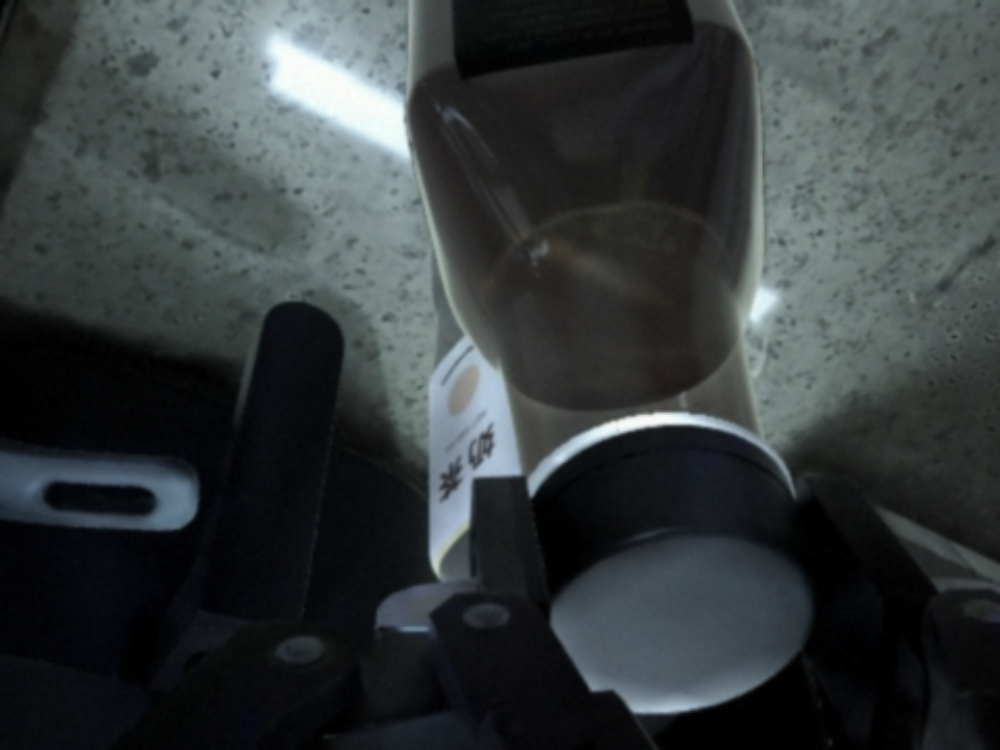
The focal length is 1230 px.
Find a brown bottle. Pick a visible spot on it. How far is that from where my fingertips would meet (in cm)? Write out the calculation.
Where the fingertips would meet: at (654, 537), depth ≈ 17.2 cm
Brown bottle: at (588, 282), depth ≈ 18.4 cm
Ahead = object depth - fingertip depth = 18.4 - 17.2 = 1.2 cm
Right of the fingertips ≈ -0.8 cm
Down from the fingertips ≈ -3.7 cm
Straight-line distance = √(ahead² + right² + down²) = √(1.2² + (-0.8)² + (-3.7)²) = 4.0 cm
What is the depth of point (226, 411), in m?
0.49
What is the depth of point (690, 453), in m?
0.15
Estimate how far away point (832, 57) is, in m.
0.43
